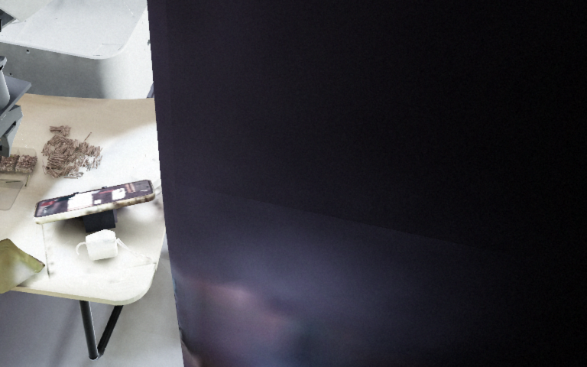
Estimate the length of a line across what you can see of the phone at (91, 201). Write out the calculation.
Actual size ≈ 15.8 cm
Edges: (33, 213), (154, 189)
Apparent size = sqrt((154 - 33)^2 + (213 - 189)^2) = 123 px
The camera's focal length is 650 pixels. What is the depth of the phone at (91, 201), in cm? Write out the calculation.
Distance = focal length * actual size / apparent size = 650 * 15.8 / 123 = 83.5 cm
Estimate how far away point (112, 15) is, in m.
1.211
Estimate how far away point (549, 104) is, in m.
0.479
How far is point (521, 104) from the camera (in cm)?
48.4
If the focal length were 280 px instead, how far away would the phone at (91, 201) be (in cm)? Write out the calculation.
Distance = focal length * actual size / apparent size = 280 * 15.8 / 123 = 36.0 cm
